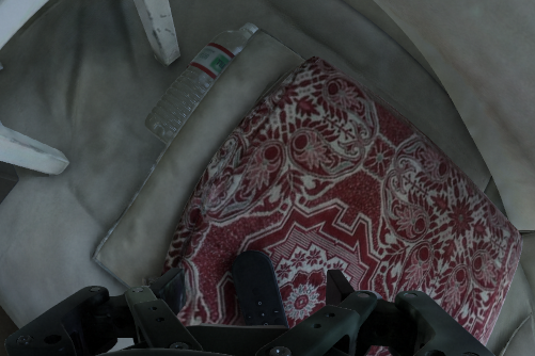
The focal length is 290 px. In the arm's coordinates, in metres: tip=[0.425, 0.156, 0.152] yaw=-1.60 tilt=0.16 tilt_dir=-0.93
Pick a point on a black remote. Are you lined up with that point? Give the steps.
Black remote: at (250, 293)
Spot straight below the gripper: (250, 257)
Gap right in the picture ≈ 0.000 m
Gap up in the picture ≈ -0.033 m
Picture right, in the arm's axes = (cos(yaw), sin(yaw)) = (cos(-1.60), sin(-1.60)) = (-0.029, -1.000)
Picture up, in the arm's axes = (-sin(yaw), cos(yaw)) = (1.000, -0.029)
Move = gap right * picture right + gap up * picture up = 0.000 * (-0.029, -1.000) + (-0.033) * (1.000, -0.029) = (-0.033, 0.001) m
Goal = tip + move = (0.425, 0.156) + (-0.033, 0.001) = (0.392, 0.157) m
Length of the move = sqrt((-0.033)^2 + 0.001^2) = 0.033 m
Lined up (within 0.02 m)? 0.033 >= 0.02, so no
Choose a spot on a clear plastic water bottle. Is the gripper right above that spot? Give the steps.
Clear plastic water bottle: at (182, 103)
Spot straight below the gripper: (250, 257)
Gap right in the picture ≈ -0.080 m
Gap up in the picture ≈ 0.164 m
Picture right, in the arm's axes = (cos(yaw), sin(yaw)) = (cos(-1.60), sin(-1.60)) = (-0.029, -1.000)
Picture up, in the arm's axes = (-sin(yaw), cos(yaw)) = (1.000, -0.029)
Move = gap right * picture right + gap up * picture up = -0.080 * (-0.029, -1.000) + 0.164 * (1.000, -0.029) = (0.166, 0.075) m
Goal = tip + move = (0.425, 0.156) + (0.166, 0.075) = (0.591, 0.231) m
Length of the move = sqrt(0.166^2 + 0.075^2) = 0.182 m
Lined up (within 0.02 m)? 0.182 >= 0.02, so no
